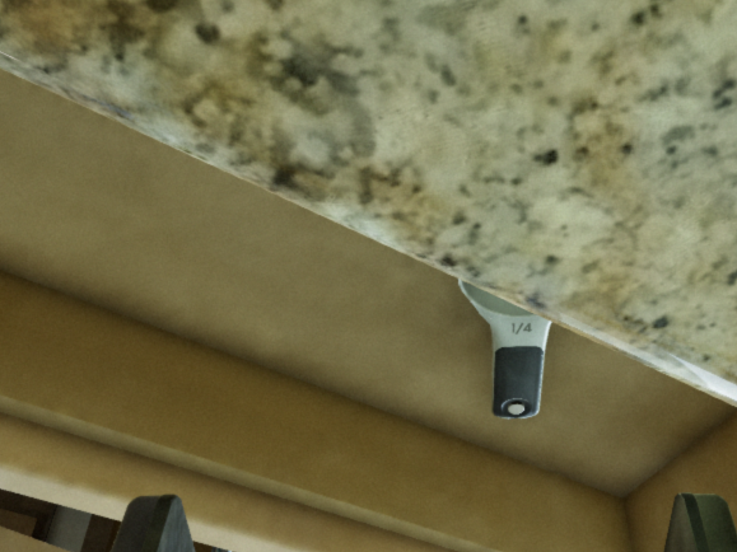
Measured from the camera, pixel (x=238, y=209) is 40.0 cm away.
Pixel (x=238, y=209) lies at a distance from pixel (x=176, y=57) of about 19.9 cm.
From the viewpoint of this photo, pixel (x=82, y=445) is 39.9 cm away.
